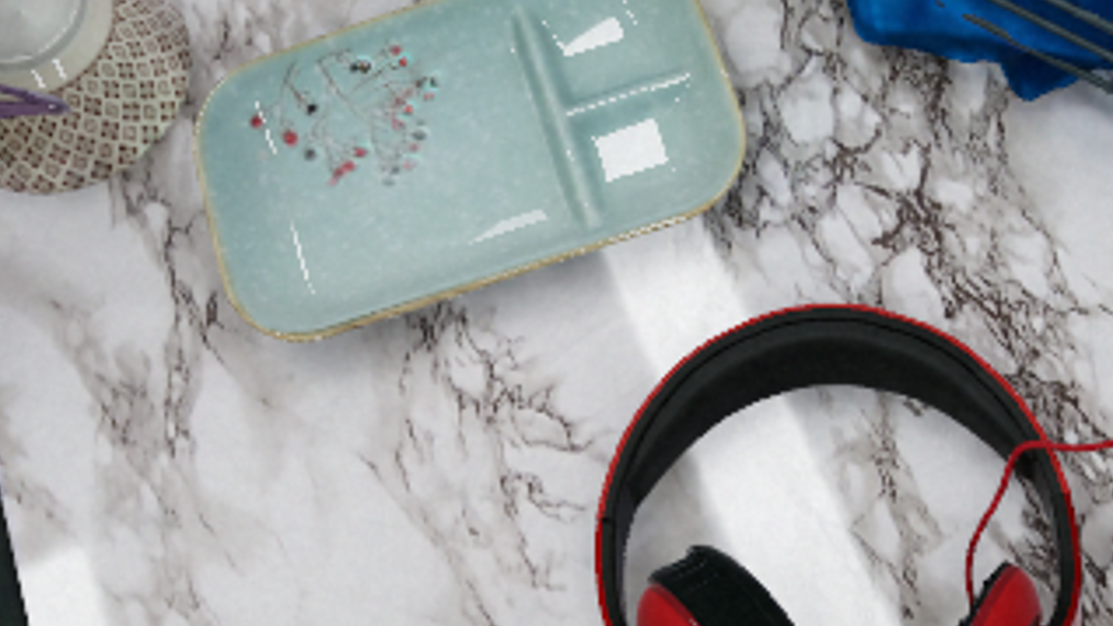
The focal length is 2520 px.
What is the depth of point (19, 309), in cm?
105.3
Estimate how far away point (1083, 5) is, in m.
0.953
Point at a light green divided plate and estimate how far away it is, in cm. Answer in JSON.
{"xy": [495, 173], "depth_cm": 103.7}
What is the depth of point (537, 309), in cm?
101.4
